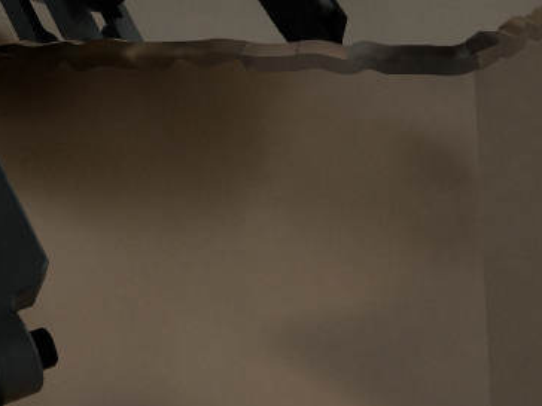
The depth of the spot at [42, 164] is 14.1 in.
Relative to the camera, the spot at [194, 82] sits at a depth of 13.4 in.
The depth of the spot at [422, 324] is 13.3 in.
